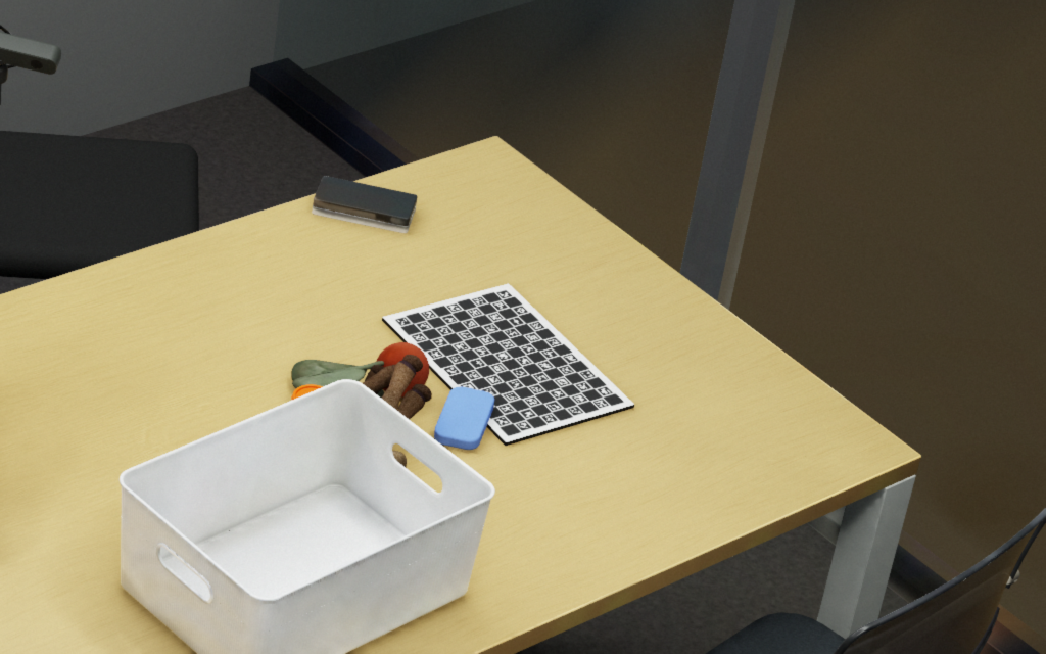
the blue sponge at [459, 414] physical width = 0.06 m
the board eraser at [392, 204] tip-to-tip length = 0.14 m
